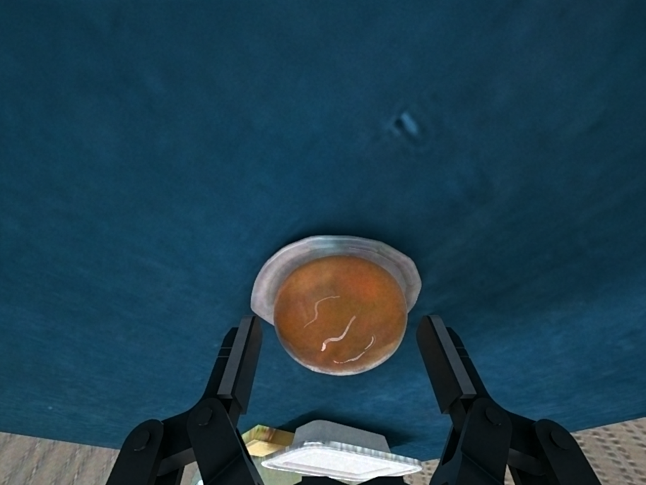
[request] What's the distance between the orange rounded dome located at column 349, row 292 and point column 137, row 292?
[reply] 13.6 cm
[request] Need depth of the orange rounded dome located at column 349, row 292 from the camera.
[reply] 9.9 cm
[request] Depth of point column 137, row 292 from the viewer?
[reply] 14.5 cm
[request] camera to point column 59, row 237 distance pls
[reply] 11.9 cm
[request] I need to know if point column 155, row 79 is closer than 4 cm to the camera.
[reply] no
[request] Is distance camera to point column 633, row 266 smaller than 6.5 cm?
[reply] no
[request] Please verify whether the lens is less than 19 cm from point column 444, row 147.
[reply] yes
